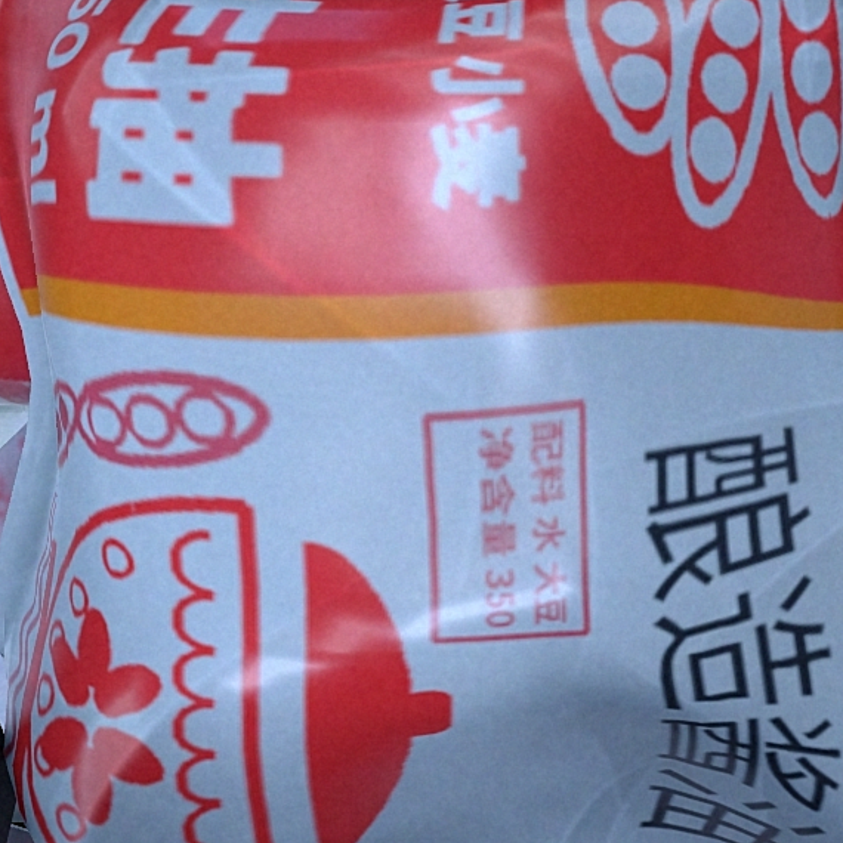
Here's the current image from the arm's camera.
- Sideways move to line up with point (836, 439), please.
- 3.3 centimetres right.
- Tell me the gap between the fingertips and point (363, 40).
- 6.4 centimetres.
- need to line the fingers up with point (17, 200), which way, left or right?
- Left.
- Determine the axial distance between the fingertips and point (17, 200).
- 3.9 centimetres.
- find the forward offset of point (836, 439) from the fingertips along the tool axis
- 1.6 centimetres.
